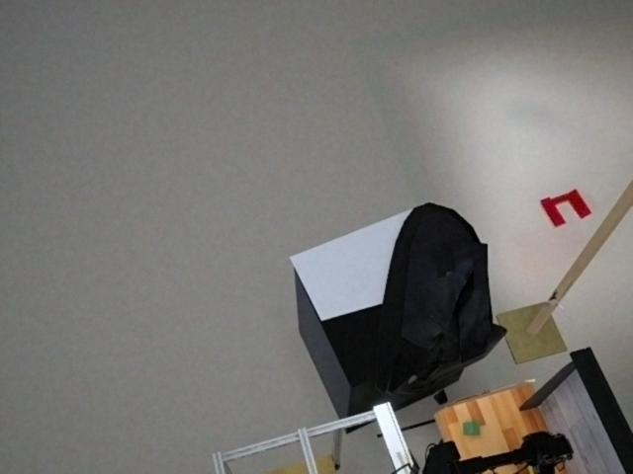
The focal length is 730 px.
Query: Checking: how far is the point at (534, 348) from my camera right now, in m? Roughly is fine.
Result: From the look of it, the point at (534, 348) is 2.4 m from the camera.
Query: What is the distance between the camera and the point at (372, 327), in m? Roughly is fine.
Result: From where the picture was taken, the point at (372, 327) is about 2.0 m away.
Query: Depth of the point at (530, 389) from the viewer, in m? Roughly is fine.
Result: The camera is separated from the point at (530, 389) by 1.8 m.
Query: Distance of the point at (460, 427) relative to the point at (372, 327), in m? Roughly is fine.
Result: Measured point to point, the point at (372, 327) and the point at (460, 427) are 0.3 m apart.
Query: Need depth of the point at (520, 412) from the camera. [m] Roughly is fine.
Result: The point at (520, 412) appears at a camera distance of 1.8 m.
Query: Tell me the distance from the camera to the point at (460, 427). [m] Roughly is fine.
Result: The photo places the point at (460, 427) at a depth of 1.8 m.
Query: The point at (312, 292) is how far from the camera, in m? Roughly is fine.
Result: The photo places the point at (312, 292) at a depth of 2.0 m.
